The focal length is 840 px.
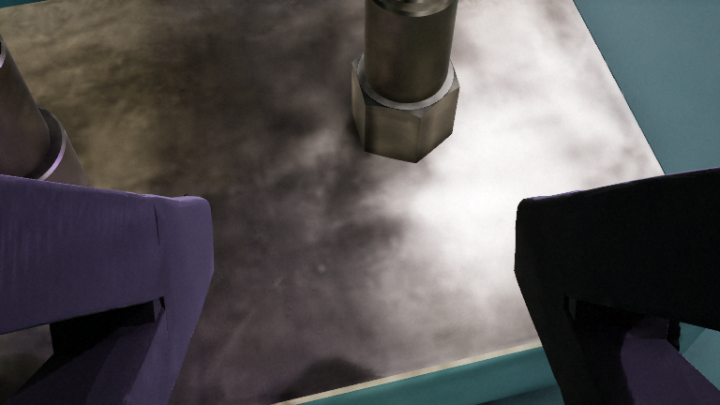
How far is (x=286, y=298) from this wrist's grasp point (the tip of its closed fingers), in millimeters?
36

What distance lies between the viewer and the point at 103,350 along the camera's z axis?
90 millimetres

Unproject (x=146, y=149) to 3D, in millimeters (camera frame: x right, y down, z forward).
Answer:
(-40, -10, 160)

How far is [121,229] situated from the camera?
0.080m

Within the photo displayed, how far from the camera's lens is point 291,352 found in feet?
0.454

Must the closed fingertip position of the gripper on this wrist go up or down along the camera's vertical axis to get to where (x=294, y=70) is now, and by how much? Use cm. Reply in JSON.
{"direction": "up", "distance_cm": 3.2}

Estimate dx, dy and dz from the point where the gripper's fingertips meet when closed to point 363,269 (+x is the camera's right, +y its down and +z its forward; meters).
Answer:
(0.000, 0.007, 0.034)

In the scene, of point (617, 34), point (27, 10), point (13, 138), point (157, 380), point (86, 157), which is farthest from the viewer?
point (617, 34)

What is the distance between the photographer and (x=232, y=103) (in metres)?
0.166

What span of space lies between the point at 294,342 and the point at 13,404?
6.0cm

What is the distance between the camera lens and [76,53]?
0.565 feet

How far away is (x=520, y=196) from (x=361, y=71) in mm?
37

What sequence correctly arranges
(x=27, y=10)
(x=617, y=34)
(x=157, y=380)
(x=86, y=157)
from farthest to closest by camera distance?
(x=617, y=34) → (x=27, y=10) → (x=86, y=157) → (x=157, y=380)

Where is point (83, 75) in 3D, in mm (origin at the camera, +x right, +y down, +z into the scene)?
(-55, -25, 169)

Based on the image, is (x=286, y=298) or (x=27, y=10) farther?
(x=27, y=10)

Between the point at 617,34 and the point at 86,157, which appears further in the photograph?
the point at 617,34

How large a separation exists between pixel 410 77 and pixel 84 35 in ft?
0.247

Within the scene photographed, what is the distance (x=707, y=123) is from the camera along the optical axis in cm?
19.6

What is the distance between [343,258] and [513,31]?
0.064 m

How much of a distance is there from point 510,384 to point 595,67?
0.217 ft

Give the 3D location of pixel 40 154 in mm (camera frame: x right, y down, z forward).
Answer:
(-52, -8, 139)

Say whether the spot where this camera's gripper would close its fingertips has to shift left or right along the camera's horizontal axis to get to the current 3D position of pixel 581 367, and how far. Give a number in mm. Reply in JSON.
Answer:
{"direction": "right", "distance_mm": 23}

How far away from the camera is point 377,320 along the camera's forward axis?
141 mm

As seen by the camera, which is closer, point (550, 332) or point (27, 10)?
point (550, 332)

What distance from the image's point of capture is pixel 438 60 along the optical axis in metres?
0.140

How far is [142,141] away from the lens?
0.161 m

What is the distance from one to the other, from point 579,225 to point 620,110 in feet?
0.281
